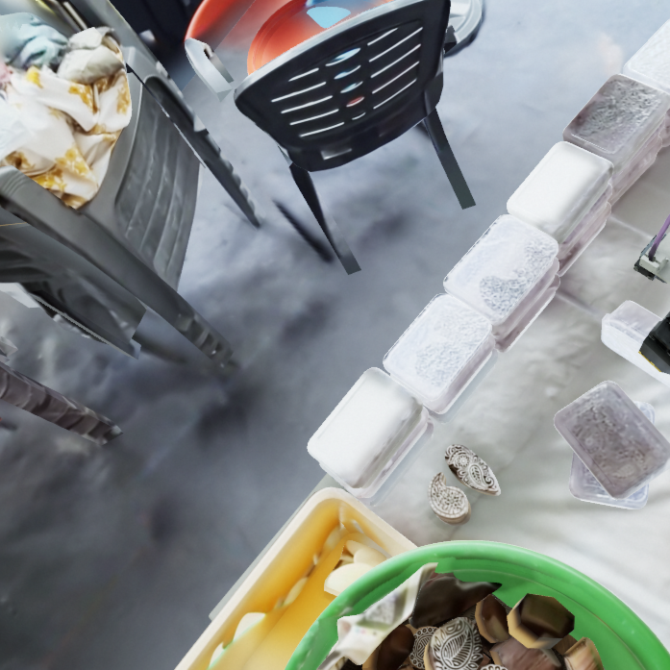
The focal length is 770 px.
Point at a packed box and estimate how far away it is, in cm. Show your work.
Location: (493, 276)
Edge pixels: (475, 244), (530, 291)
Apparent size = sqrt((530 - 475)**2 + (291 - 244)**2) = 72 px
Real size ~ 9.6 cm
Distance from the camera = focal length * real size / apparent size = 770 * 9.6 / 72 = 102.7 cm
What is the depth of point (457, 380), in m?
0.989
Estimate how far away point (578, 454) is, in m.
0.910
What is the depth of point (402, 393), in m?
0.949
